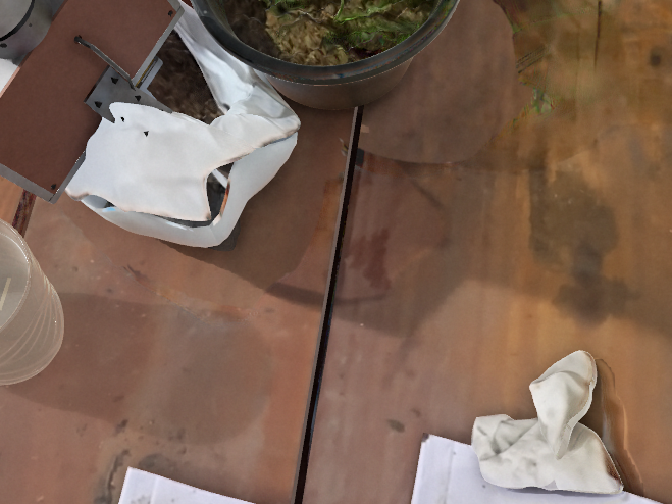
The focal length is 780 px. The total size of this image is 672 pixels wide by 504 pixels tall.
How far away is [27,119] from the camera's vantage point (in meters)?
0.457

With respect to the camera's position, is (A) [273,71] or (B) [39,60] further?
(A) [273,71]

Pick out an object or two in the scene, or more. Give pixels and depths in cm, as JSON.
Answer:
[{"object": "potted plant", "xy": [307, 14], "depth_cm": 58.9}, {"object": "crumpled off-white cloth", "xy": [518, 451], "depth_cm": 49.8}]

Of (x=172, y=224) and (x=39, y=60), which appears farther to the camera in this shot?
(x=172, y=224)

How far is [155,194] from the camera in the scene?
0.505m

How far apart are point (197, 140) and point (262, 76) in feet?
0.374

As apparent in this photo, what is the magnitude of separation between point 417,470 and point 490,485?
50 millimetres

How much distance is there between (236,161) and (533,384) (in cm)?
25.1

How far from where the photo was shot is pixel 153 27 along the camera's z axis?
1.661ft

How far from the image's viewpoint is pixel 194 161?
1.666ft

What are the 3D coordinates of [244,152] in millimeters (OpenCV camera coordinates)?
(-59, -65, 518)

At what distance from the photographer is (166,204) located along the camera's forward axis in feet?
1.667

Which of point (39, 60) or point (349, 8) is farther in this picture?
point (349, 8)

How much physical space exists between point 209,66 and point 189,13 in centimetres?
4.7

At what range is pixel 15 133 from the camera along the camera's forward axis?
45.5 cm

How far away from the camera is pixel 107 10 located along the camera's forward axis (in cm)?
46.9

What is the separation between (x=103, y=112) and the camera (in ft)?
1.644

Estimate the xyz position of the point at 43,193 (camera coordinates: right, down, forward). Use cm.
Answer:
(-17.8, -3.5, 49.4)
